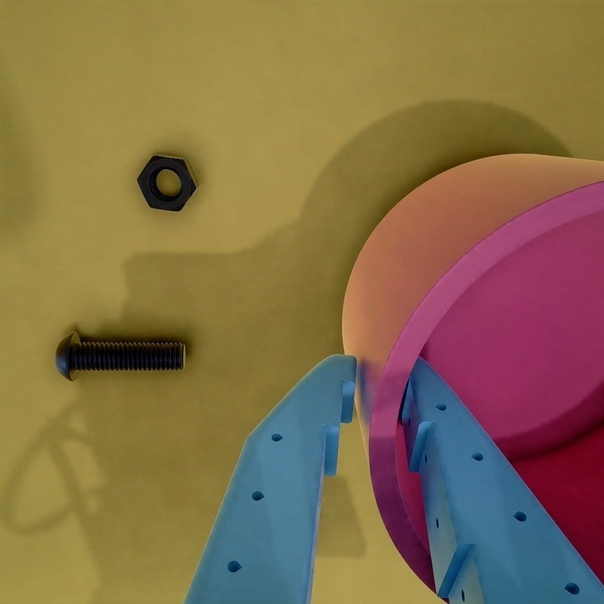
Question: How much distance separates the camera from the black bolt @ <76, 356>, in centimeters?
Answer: About 15.8 cm

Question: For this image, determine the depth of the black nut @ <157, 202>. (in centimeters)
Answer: About 15.0 cm

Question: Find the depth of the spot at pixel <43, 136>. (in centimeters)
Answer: About 15.1 cm

